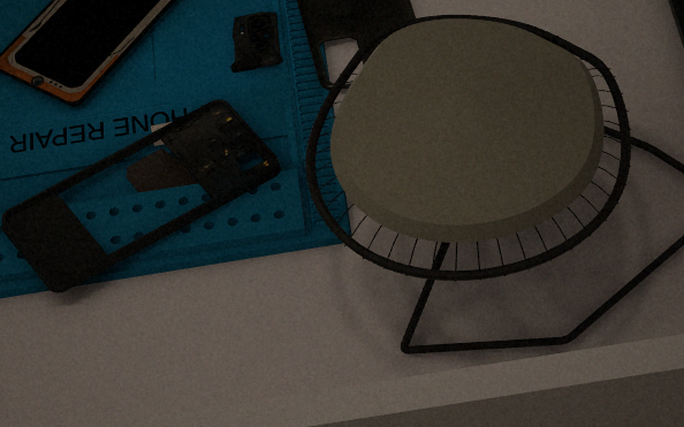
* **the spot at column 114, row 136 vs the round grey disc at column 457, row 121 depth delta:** 16.3 cm
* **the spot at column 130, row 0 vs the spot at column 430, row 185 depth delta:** 23.6 cm
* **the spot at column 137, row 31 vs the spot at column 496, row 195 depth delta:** 22.5 cm
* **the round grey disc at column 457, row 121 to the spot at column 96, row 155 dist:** 26.2 cm
